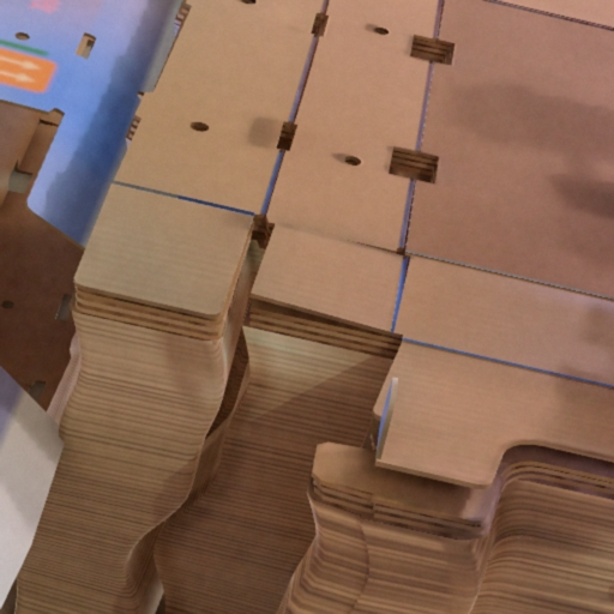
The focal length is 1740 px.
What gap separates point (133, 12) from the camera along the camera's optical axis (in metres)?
1.383

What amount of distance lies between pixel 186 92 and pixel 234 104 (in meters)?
0.033

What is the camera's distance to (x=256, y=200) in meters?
1.065

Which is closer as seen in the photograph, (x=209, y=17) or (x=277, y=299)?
(x=277, y=299)

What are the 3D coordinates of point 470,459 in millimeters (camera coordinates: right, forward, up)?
(82, 874, -77)

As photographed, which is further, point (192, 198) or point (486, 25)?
point (486, 25)

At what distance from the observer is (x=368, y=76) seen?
1.226 metres

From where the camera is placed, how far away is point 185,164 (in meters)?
1.085

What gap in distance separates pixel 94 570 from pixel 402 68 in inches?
16.47

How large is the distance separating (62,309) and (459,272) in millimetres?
497

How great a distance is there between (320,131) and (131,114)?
0.191m

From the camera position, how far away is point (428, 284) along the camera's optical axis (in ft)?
3.355

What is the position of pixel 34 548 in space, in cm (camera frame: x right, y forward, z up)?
(-17.1, 109.4, -15.2)

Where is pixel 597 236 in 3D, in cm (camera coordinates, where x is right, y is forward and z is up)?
(18.4, 110.3, 4.4)

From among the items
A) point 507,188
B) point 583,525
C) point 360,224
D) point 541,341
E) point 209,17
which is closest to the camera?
point 583,525

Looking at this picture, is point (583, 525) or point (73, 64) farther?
point (73, 64)

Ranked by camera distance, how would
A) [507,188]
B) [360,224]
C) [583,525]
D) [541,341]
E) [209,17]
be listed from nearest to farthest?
[583,525] < [541,341] < [360,224] < [507,188] < [209,17]

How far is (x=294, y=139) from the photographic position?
113.3 centimetres

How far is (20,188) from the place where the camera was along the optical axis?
1.576 metres

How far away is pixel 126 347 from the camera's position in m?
0.973

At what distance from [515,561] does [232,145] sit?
13.11 inches

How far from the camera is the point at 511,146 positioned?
1180 millimetres

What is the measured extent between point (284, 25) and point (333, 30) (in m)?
0.037
